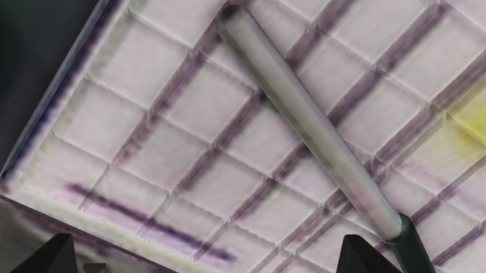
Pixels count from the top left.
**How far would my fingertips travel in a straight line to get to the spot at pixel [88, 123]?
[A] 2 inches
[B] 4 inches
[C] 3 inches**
A

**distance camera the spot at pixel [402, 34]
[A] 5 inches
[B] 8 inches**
A

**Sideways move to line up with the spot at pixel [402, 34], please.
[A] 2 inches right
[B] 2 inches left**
A

